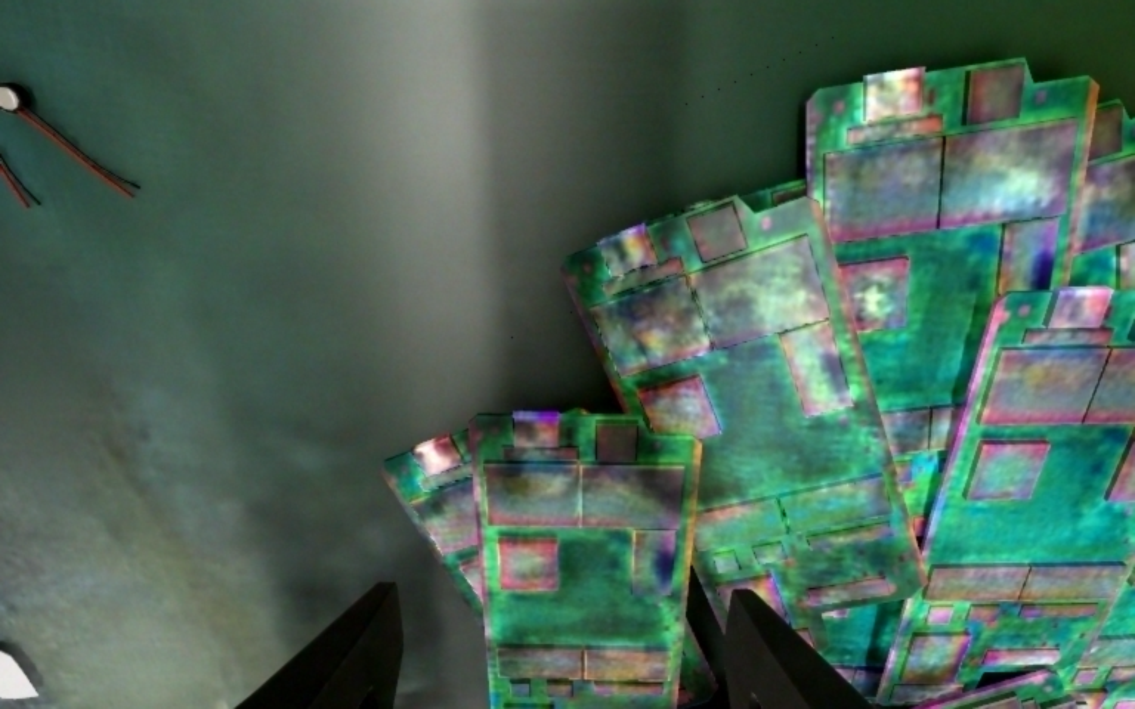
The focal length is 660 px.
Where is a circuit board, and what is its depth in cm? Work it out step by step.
Pixel: (606, 497)
Edge pixels: (478, 559), (691, 559)
Apparent size = 691 − 478 = 213 px
Actual size ≈ 3.9 cm
Depth = focal length × actual size / apparent size = 660 × 3.9 / 213 = 12.1 cm
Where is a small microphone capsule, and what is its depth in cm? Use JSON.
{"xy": [9, 95], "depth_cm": 8.8}
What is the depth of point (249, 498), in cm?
12.2
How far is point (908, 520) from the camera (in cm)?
11.4
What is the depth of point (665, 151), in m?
0.10
